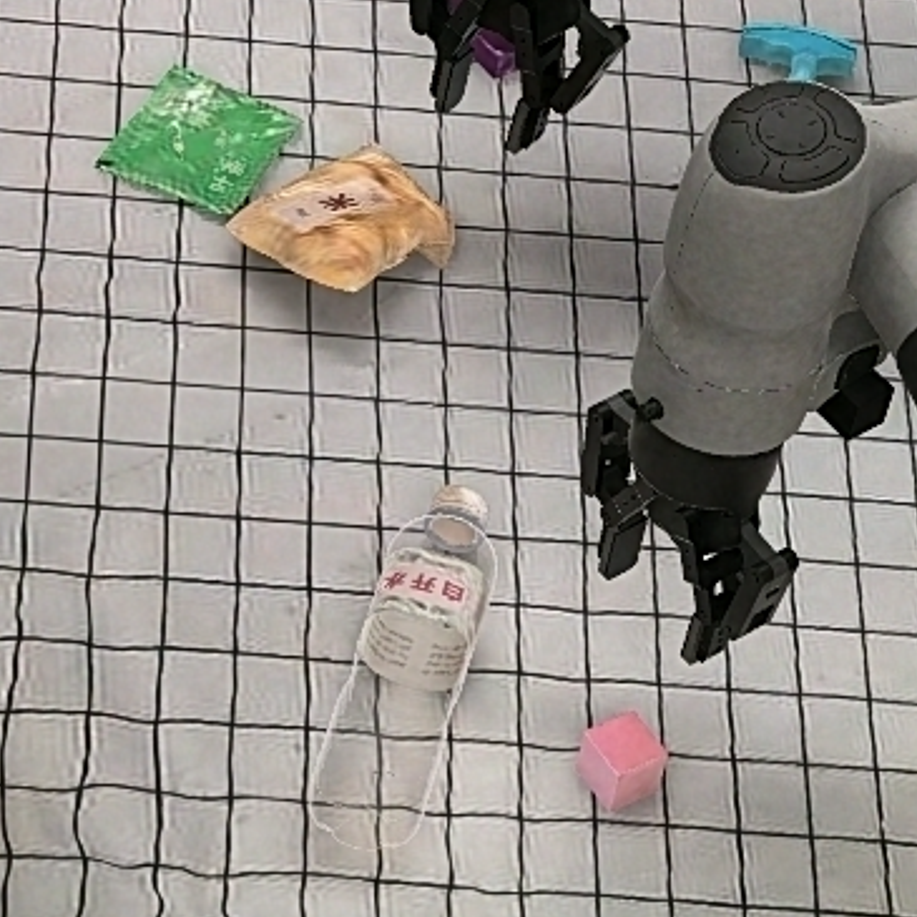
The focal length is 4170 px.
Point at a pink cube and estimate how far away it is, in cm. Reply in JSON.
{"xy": [606, 759], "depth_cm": 214.6}
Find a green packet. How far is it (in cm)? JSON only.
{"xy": [202, 157], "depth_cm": 242.7}
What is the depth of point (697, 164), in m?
1.91
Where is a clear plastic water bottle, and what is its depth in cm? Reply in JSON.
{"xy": [433, 558], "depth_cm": 218.5}
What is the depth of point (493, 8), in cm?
229.7
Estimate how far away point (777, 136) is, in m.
1.90
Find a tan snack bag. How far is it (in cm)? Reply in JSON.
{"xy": [317, 212], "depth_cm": 236.8}
